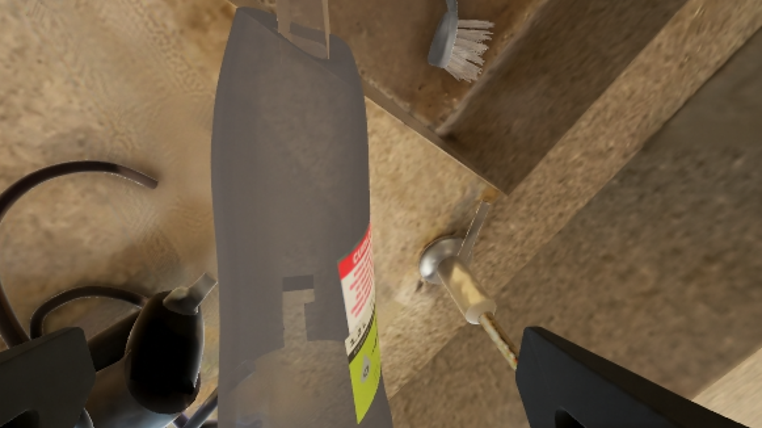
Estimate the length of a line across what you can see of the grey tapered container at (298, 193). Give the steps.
Real span ~ 8.1 cm
Edges: (212, 196), (369, 191)
Apparent span = sqrt((369 - 212)**2 + (196 - 191)**2) = 157 px
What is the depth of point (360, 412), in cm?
22.6
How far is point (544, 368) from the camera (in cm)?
7.1
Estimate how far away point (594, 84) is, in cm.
29.5
